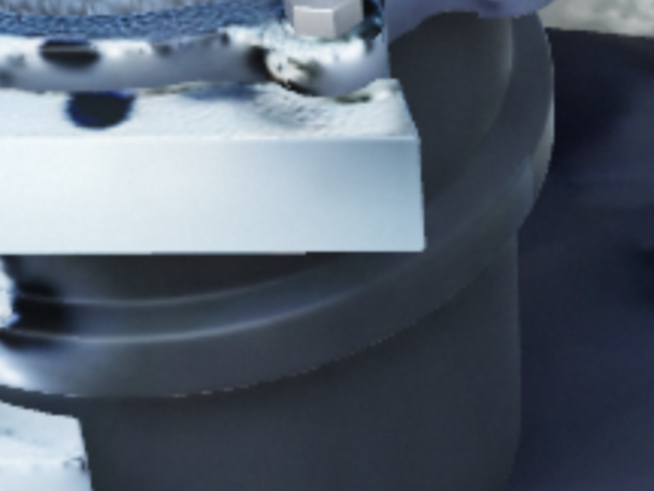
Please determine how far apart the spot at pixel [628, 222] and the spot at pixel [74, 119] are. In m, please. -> 0.208
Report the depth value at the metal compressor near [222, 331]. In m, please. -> 0.441
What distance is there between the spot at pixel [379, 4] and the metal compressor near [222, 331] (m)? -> 0.064
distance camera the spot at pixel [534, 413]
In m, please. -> 0.557
